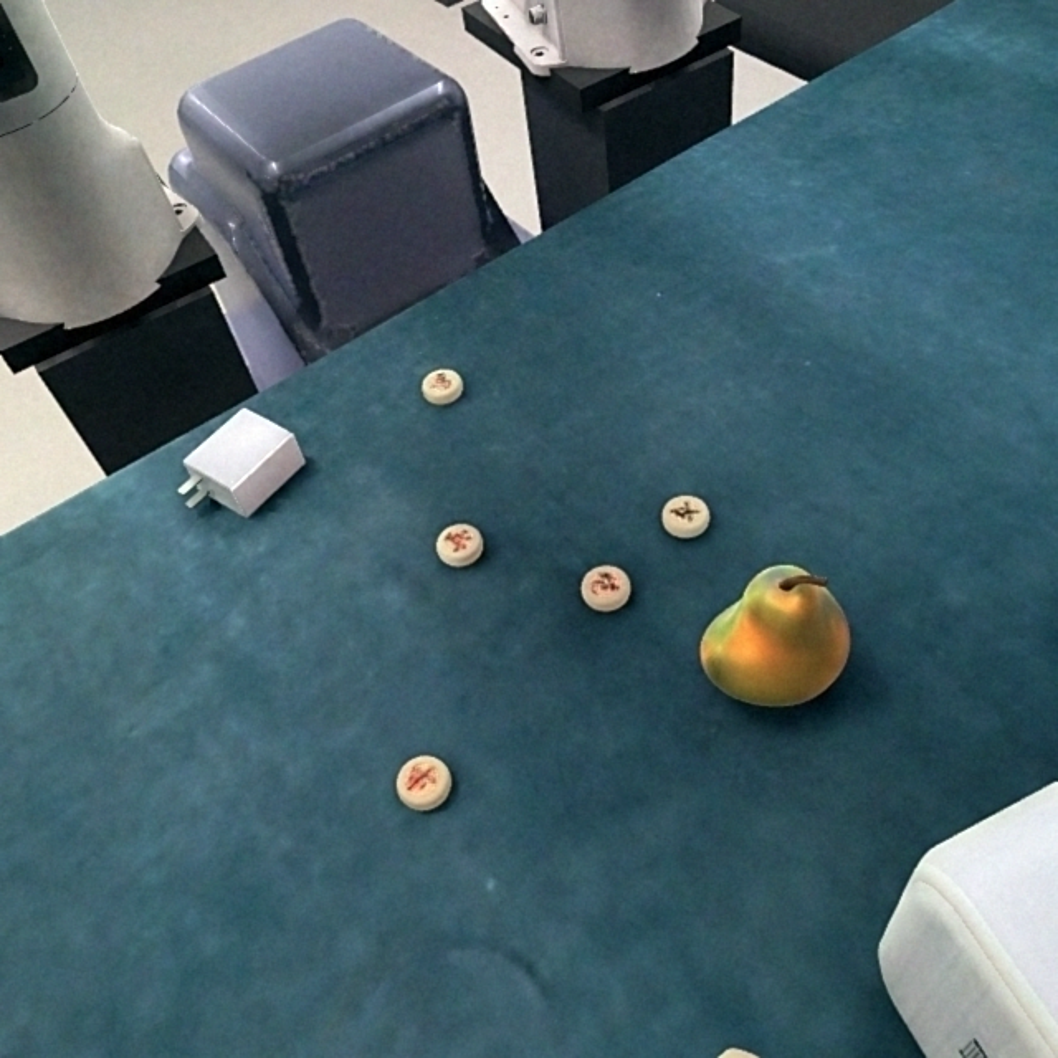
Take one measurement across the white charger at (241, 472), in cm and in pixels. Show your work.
Real size ≈ 5.3 cm
Edges: (210, 437), (265, 499)
Size in pixels = √((265 − 210)² + (499 − 437)²) = 83 px
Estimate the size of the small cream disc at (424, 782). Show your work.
Real size ≈ 2.7 cm
Edges: (396, 782), (451, 782)
Size in pixels = 451 − 396 = 55 px
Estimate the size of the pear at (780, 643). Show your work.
Real size ≈ 6.7 cm
Edges: (731, 695), (829, 592)
Size in pixels = √((829 − 731)² + (695 − 592)²) = 142 px
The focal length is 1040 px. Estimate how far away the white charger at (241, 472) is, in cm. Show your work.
Distance from the camera = focal length × real size ÷ size in pixels = 1040 × 5.3 ÷ 83 = 66.4 cm
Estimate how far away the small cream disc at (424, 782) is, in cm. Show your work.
Distance from the camera = focal length × real size ÷ size in pixels = 1040 × 2.7 ÷ 55 = 51.1 cm
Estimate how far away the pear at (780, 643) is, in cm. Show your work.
Distance from the camera = focal length × real size ÷ size in pixels = 1040 × 6.7 ÷ 142 = 49.1 cm
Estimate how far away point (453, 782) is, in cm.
51.4
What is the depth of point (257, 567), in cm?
61.4
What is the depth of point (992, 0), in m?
0.910
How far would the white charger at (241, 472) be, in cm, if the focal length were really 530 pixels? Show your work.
Distance from the camera = focal length × real size ÷ size in pixels = 530 × 5.3 ÷ 83 = 33.8 cm
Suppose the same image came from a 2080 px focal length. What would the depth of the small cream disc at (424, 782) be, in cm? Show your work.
Distance from the camera = focal length × real size ÷ size in pixels = 2080 × 2.7 ÷ 55 = 102.1 cm
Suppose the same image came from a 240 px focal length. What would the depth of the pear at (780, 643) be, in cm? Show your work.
Distance from the camera = focal length × real size ÷ size in pixels = 240 × 6.7 ÷ 142 = 11.3 cm
